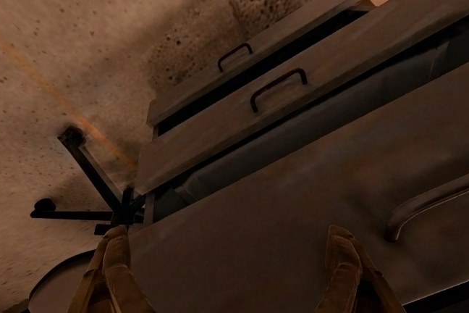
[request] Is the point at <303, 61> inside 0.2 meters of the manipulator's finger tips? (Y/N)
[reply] N
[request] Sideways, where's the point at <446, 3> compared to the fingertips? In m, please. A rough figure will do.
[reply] Right: 0.32 meters
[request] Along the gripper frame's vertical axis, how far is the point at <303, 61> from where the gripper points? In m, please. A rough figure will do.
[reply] Up: 0.16 meters
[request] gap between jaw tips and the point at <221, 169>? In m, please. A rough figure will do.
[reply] 0.35 meters
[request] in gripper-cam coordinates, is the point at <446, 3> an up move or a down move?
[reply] Up
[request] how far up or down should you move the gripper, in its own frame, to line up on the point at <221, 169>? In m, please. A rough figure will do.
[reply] Down: 0.07 meters
